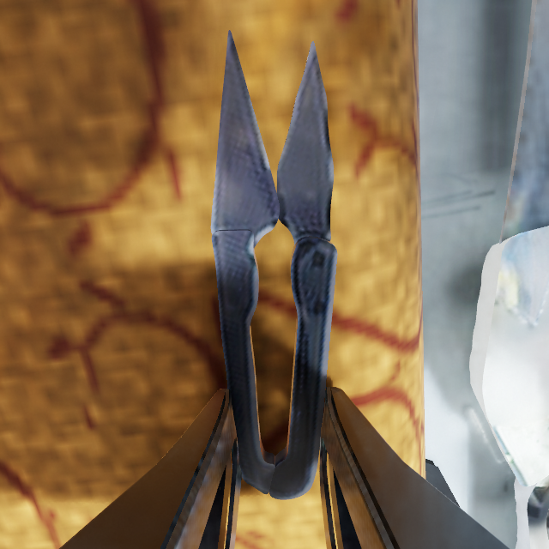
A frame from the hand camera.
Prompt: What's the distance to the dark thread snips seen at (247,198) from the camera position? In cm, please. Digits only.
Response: 8.6

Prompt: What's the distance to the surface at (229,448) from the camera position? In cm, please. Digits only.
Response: 8.4

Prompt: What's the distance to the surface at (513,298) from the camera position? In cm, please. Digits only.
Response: 30.5

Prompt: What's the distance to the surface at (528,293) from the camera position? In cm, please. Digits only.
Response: 30.4

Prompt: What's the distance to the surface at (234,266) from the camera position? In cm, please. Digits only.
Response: 8.9

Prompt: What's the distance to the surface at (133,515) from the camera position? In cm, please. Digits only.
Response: 5.3

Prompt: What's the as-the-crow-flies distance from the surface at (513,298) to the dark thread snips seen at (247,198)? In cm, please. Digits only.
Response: 29.5

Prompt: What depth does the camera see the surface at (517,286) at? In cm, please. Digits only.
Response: 30.3

